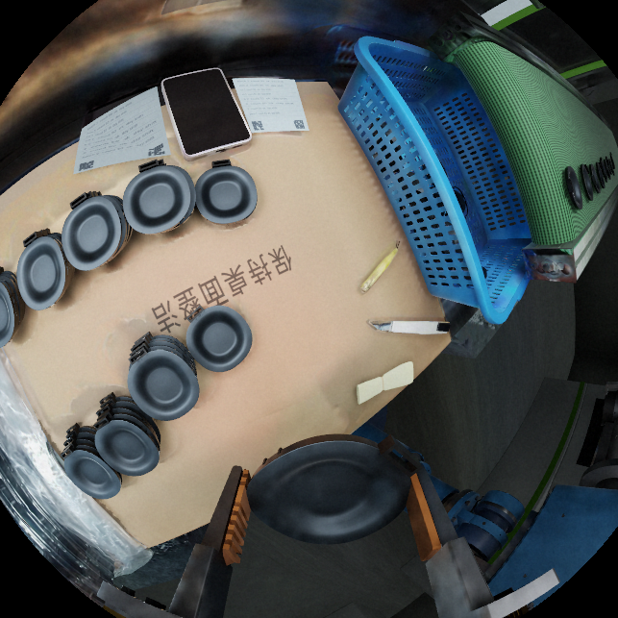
1. Estimate, in the real 3D scene, the distance from the white paper label located at (x=262, y=97) to point (x=447, y=287).
34.5 cm
2. Tell me the distance from the viewpoint to the white paper label located at (x=262, y=97).
24.4 cm
3. the depth at the dark round dish located at (x=298, y=487)?
8.6 cm
